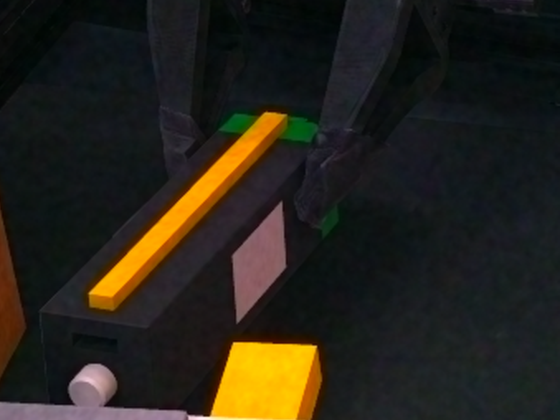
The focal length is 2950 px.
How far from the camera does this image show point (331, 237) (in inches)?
41.76

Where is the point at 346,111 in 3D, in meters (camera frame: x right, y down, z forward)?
(0.021, -0.032, 0.949)

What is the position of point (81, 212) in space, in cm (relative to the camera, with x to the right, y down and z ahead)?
(-7.3, 0.1, 108.9)

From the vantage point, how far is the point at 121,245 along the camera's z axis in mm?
907

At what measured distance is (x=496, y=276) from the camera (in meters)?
1.033

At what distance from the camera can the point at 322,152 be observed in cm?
95.1

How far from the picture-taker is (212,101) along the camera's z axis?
3.243 feet

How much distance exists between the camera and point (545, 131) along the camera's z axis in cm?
109.7

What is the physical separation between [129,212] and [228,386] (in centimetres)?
28.5

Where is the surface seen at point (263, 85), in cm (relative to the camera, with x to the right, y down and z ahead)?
(-0.6, -4.8, 114.2)

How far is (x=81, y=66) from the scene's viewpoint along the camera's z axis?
1166mm

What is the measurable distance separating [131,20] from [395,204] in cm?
17.2

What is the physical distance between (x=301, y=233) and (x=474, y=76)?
0.190 m

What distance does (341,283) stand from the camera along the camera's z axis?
1039mm

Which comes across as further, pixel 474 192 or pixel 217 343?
pixel 474 192

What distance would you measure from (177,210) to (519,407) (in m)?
0.143

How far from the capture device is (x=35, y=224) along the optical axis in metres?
1.087

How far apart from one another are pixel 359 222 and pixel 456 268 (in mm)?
46

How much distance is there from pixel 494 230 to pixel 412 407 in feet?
0.315
